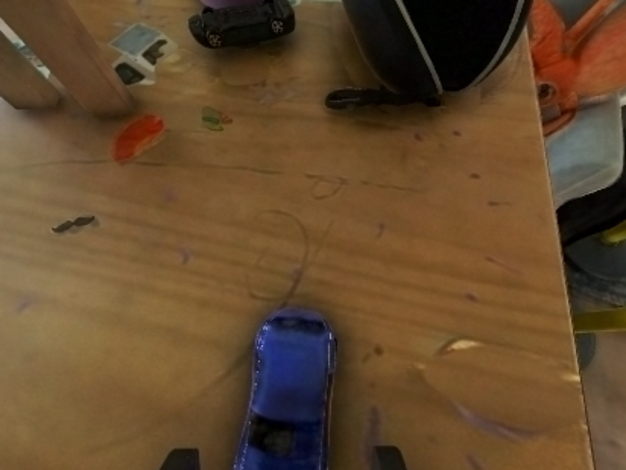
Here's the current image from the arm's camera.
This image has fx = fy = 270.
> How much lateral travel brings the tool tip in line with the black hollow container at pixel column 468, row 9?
right 11.4 centimetres
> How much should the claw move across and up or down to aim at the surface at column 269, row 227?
left 1.6 centimetres, then up 6.1 centimetres
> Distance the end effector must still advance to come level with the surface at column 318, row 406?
1.9 centimetres
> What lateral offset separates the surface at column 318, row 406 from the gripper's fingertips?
right 0.9 centimetres
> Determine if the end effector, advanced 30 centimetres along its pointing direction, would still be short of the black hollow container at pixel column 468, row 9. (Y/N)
N
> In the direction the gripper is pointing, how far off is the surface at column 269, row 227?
7.9 centimetres
